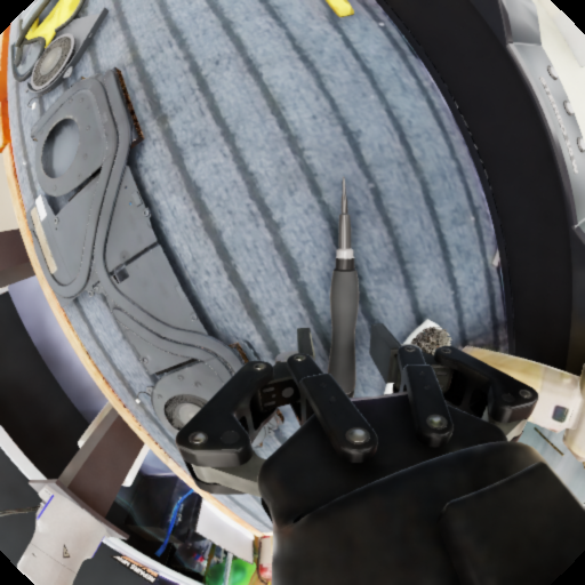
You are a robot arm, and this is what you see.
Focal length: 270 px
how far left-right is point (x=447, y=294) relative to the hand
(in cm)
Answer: Right by 8.4 cm
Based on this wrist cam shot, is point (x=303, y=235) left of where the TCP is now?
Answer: Yes
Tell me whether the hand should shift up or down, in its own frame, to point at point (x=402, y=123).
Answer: Up
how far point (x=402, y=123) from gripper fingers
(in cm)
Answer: 15.0 cm
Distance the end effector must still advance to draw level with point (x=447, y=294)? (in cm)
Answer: 1.2 cm
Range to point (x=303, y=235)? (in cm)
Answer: 16.5 cm
